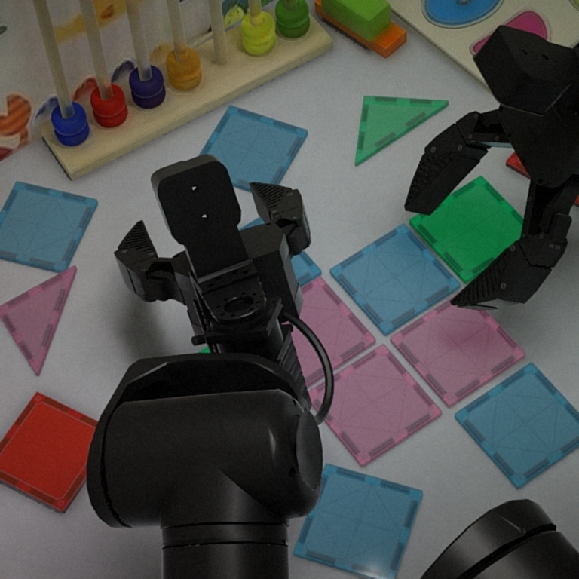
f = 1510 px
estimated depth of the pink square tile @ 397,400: 1.14m
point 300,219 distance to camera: 1.10m
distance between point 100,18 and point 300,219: 0.28m
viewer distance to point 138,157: 1.29m
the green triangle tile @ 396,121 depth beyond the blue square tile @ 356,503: 0.19m
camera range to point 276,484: 0.85m
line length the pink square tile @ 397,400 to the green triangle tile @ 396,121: 0.27m
